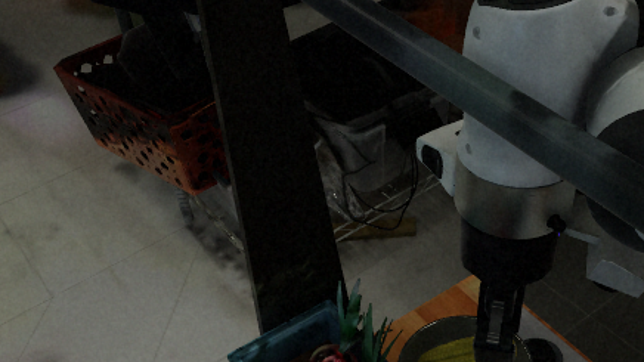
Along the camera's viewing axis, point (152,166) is 172.1 cm out.
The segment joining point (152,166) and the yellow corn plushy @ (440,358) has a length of 111.1 cm.
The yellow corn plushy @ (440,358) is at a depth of 72.2 cm.
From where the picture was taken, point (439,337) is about 78.2 cm away.
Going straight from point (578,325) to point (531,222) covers 110.0 cm.
